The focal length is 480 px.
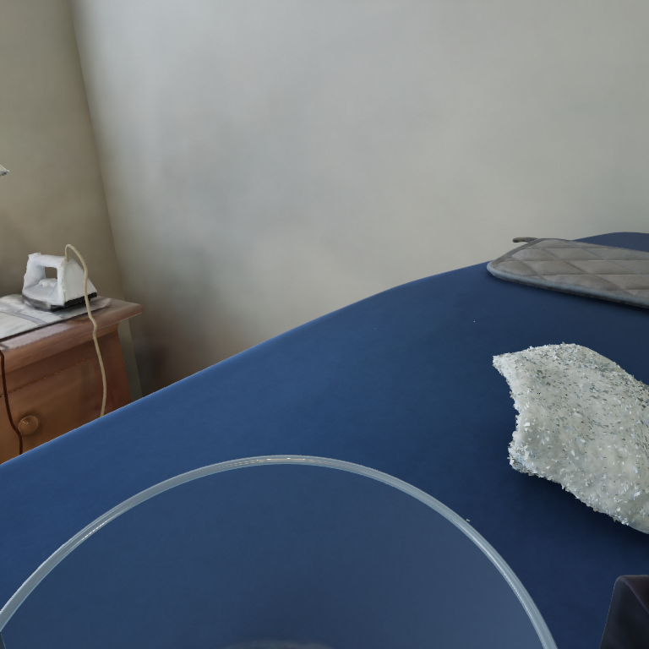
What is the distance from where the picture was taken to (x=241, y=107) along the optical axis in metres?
1.118

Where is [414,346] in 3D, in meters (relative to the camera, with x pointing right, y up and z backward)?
(0.068, -0.017, -0.362)

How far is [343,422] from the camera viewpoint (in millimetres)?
272

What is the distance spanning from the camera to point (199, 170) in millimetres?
1266

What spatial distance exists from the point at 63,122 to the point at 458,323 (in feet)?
4.859

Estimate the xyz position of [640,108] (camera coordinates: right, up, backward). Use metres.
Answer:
(0.453, 0.310, -0.685)

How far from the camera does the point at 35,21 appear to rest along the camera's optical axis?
131.4 cm

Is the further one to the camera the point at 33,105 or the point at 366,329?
the point at 33,105

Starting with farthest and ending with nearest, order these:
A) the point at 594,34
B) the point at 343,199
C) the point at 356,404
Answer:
the point at 343,199
the point at 594,34
the point at 356,404

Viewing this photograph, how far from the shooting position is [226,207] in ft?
4.104

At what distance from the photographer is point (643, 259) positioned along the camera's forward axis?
553 millimetres

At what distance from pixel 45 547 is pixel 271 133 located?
3.405 ft

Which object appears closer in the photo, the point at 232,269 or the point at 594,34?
the point at 594,34

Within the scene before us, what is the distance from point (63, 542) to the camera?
0.196 m

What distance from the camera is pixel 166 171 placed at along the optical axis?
134.9 cm

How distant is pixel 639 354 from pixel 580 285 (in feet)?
0.417

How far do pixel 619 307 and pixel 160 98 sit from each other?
4.055 ft

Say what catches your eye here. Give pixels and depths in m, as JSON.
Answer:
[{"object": "white towel", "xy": [601, 433], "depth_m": 0.194}, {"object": "white clothes iron", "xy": [49, 297], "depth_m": 1.170}]
